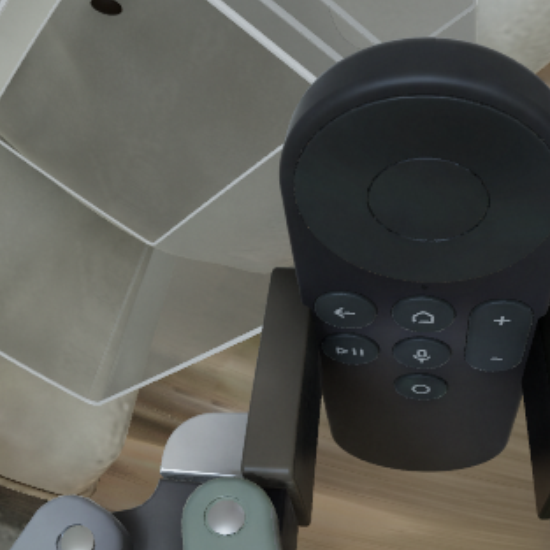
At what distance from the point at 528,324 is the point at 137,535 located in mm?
63

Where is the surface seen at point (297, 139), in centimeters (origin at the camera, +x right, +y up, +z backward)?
(0.3, 1.5, -7.9)

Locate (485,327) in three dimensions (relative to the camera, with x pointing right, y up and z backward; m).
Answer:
(0.031, -0.008, -0.101)

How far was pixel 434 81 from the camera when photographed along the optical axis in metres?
0.068

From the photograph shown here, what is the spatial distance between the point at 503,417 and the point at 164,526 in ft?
0.229

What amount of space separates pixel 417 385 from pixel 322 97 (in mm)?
63

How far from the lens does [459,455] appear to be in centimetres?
14.5

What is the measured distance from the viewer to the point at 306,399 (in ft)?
0.334

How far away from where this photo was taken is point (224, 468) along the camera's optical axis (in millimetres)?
93

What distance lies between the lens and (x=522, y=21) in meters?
0.279

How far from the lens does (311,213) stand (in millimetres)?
88

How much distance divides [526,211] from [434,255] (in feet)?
0.048

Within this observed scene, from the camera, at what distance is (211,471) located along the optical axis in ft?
0.304

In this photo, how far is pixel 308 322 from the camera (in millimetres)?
104
